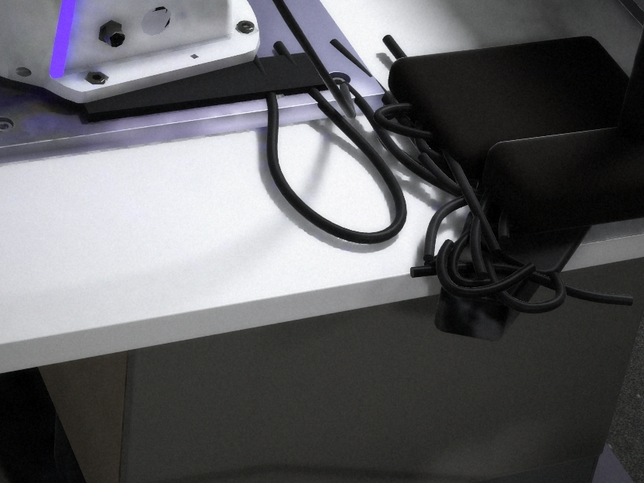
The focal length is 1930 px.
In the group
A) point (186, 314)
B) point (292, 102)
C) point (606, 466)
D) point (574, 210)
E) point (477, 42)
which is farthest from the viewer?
point (606, 466)

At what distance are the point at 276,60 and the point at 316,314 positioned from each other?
0.782 ft

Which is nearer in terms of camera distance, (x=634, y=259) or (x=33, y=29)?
(x=33, y=29)

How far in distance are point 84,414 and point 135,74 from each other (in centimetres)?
26.9

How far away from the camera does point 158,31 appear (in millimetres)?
1368

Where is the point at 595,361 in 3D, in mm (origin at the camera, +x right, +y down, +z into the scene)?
(211, 92, 1491)

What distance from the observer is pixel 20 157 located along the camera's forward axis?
1.307 meters

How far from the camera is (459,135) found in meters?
1.340

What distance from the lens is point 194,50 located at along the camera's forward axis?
1.388m

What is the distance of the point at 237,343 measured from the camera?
132.7 cm

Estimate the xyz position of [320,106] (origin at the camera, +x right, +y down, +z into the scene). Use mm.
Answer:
(-1, -96, 1380)

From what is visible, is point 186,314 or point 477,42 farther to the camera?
point 477,42

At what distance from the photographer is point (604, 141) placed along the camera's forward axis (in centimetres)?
132.6

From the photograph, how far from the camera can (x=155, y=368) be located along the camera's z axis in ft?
4.304

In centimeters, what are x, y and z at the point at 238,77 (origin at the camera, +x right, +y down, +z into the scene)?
(-6.0, -11.8, 138.5)

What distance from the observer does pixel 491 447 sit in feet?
4.949

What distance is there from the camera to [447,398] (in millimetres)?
1450

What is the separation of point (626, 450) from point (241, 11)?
1015mm

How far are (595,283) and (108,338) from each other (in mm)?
412

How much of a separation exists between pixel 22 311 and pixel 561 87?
445 millimetres

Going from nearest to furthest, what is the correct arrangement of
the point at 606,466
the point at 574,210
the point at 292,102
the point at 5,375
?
the point at 574,210 < the point at 292,102 < the point at 5,375 < the point at 606,466

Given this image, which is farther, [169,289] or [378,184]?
[378,184]

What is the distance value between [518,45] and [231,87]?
224mm
